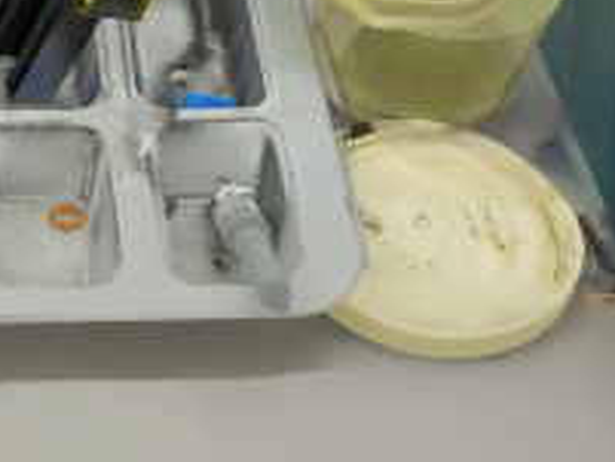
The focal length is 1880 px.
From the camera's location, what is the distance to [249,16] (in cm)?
92.3

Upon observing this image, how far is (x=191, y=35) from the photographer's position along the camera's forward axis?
3.107ft

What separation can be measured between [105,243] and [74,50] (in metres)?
0.107

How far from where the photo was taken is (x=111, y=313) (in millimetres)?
776

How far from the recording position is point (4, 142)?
0.846 meters

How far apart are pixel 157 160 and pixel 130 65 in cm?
5.2

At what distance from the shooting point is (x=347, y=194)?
0.843 m

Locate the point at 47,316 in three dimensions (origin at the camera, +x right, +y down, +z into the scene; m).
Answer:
(-0.107, 0.035, 0.770)

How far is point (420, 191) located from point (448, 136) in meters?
0.042

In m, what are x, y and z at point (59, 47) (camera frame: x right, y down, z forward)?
(-0.115, -0.086, 0.870)

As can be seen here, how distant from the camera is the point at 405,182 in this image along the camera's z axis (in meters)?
0.889

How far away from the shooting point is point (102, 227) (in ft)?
2.720

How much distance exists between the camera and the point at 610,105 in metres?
0.905

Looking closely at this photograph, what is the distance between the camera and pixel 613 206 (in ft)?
2.969

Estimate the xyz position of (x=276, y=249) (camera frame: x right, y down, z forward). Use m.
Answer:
(-0.014, 0.008, 0.843)
